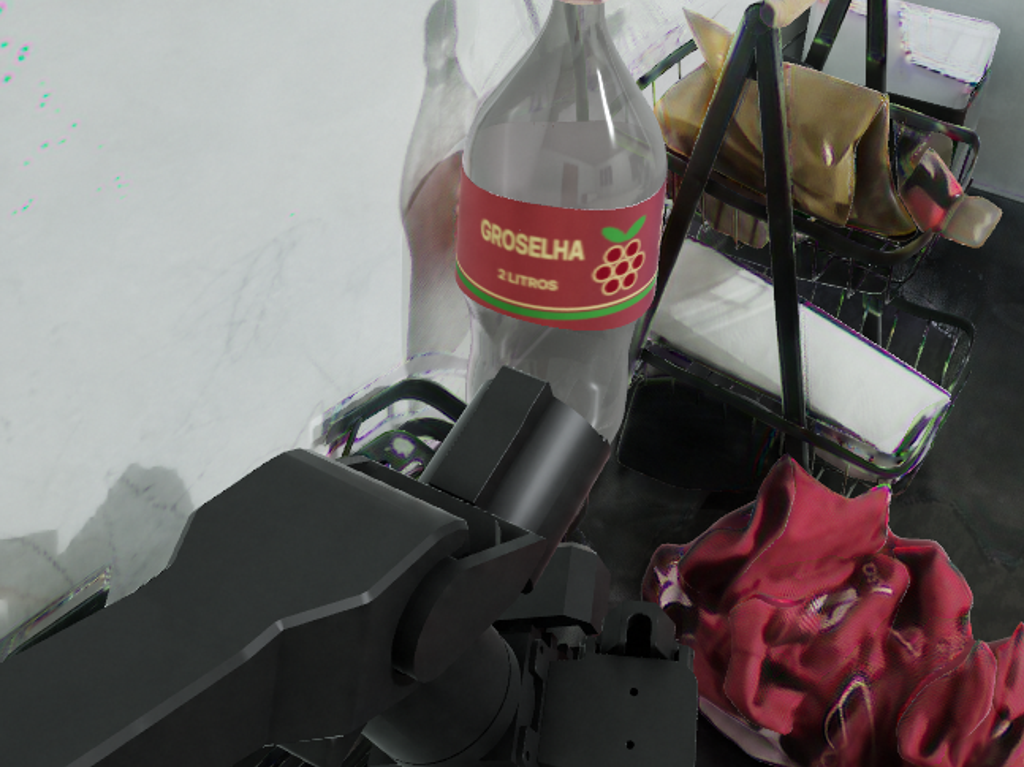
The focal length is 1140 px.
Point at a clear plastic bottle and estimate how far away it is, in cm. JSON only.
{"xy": [591, 215], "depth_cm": 60.8}
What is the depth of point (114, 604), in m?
0.277
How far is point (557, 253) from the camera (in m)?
0.618
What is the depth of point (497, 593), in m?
0.353
